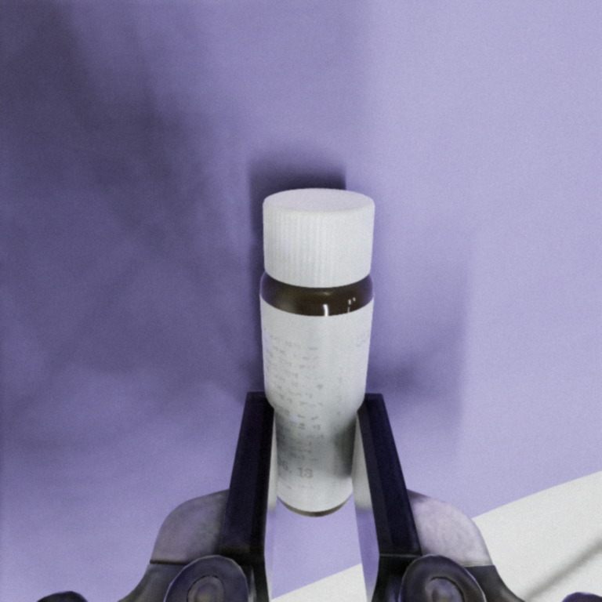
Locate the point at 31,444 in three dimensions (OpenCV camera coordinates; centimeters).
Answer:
(-8.3, 4.4, 12.0)

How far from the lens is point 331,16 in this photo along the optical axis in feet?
0.248

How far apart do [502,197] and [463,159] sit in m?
0.013

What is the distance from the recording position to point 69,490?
0.128 metres

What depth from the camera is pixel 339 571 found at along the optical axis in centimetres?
14.1

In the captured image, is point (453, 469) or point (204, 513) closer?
point (204, 513)

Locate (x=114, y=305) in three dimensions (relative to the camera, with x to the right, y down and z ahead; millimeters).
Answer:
(-48, 1, 101)

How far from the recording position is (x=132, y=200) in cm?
9.0

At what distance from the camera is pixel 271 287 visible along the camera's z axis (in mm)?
75

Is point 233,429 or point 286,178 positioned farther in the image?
point 233,429

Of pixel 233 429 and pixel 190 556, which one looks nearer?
pixel 190 556

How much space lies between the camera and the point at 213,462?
121mm

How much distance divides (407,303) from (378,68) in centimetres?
5.3

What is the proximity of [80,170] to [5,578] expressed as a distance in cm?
15.8

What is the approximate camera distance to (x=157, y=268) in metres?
0.097

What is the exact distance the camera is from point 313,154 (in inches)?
3.36

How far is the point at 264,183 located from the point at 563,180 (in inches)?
2.62
